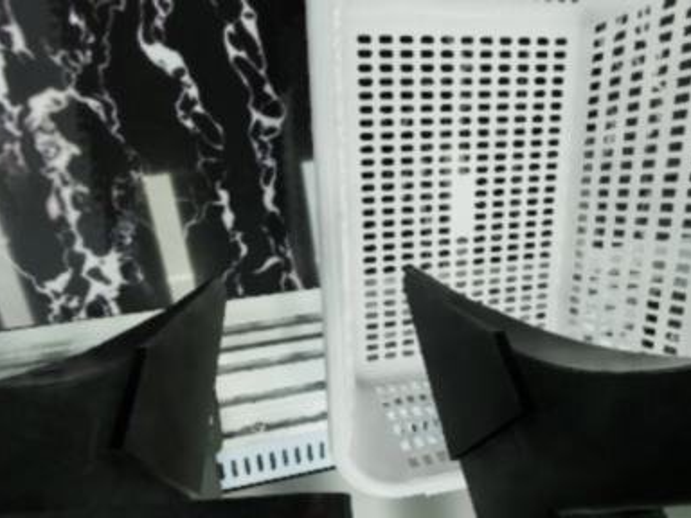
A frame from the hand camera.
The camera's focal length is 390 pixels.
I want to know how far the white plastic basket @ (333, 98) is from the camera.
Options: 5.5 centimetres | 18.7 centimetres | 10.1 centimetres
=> 18.7 centimetres
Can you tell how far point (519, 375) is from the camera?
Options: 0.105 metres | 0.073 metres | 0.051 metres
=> 0.073 metres
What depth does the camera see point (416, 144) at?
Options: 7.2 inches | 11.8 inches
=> 11.8 inches
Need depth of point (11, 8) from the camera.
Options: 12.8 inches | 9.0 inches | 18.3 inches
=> 9.0 inches
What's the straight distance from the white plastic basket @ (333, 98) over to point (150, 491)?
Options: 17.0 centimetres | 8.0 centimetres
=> 17.0 centimetres
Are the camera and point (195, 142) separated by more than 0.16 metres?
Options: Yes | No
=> Yes
